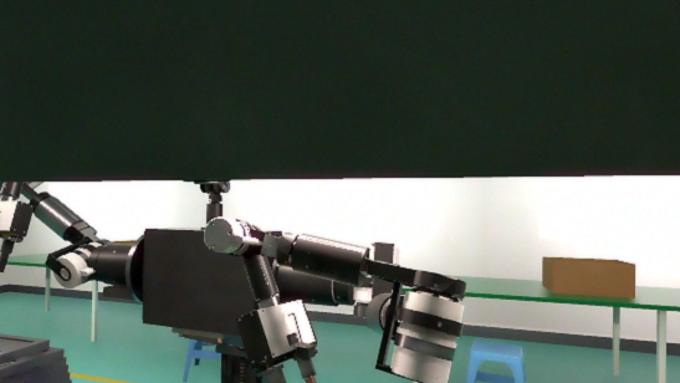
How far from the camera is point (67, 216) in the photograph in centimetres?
132.2

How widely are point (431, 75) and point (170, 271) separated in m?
0.822

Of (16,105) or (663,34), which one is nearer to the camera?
(663,34)

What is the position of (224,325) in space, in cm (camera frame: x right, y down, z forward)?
(-28.3, 32.7, 104.9)

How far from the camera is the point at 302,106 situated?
0.650 meters

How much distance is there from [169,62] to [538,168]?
22.18 inches

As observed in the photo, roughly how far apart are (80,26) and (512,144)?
726mm

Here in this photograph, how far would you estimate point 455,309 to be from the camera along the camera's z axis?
61.0 centimetres

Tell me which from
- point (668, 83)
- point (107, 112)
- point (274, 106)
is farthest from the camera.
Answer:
point (107, 112)

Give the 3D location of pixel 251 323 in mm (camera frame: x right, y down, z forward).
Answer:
(-139, 208, 679)

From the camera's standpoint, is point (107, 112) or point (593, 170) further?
point (107, 112)

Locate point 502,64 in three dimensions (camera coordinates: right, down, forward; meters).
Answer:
(0.203, -0.159, 0.593)

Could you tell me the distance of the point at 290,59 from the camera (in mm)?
659

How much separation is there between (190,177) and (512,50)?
0.485m

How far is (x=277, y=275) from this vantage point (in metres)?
1.043

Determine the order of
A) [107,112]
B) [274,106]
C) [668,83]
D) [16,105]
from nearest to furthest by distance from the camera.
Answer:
[668,83] < [274,106] < [107,112] < [16,105]

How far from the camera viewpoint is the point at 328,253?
0.669m

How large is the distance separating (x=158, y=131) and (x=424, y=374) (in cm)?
54.0

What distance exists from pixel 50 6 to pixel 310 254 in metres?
0.645

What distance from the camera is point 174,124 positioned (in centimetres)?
69.7

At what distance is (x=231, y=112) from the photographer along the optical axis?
2.215 feet

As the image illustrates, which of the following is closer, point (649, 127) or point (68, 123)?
point (649, 127)

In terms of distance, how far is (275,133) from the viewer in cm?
65.7
